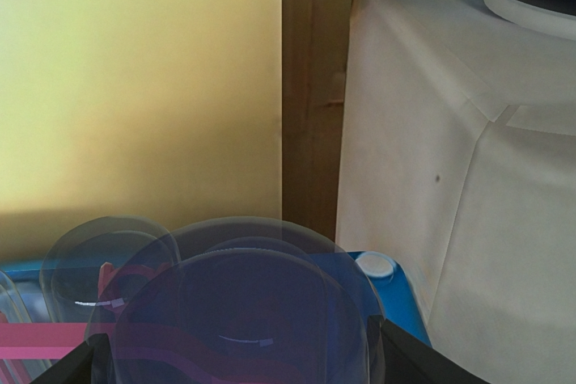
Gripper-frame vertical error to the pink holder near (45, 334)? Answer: down 1.4 in
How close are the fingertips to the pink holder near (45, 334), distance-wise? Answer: approximately 3.4 in
